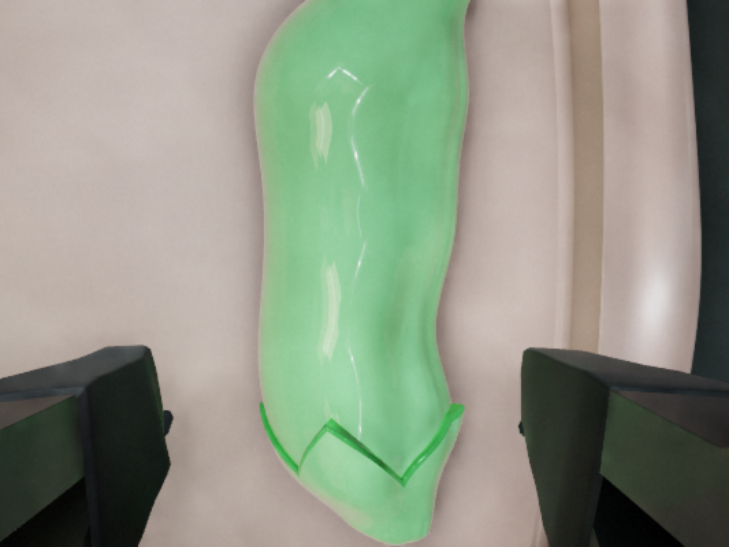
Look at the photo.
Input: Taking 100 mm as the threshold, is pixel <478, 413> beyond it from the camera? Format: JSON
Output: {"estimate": true}
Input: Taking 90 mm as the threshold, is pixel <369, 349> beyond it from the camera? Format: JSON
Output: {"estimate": true}
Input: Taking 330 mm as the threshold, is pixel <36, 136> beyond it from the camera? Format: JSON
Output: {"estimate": false}
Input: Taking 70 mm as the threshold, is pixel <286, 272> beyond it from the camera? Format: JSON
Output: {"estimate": true}
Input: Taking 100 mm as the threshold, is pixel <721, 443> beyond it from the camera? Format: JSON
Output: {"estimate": false}
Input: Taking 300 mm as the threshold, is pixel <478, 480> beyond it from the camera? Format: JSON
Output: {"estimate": false}
